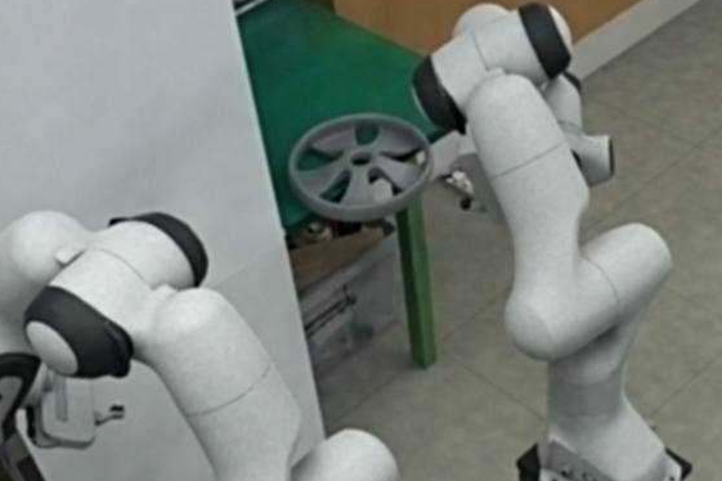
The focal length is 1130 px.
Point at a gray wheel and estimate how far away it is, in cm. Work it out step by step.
Pixel: (340, 147)
Edges: (286, 167), (433, 167)
Apparent span = 433 - 286 = 147 px
True span ~ 29.3 cm
Depth = focal length * true span / apparent span = 1130 * 29.3 / 147 = 225.2 cm
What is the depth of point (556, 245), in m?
1.43
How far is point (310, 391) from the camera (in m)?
2.54
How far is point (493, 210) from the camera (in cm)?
205.2
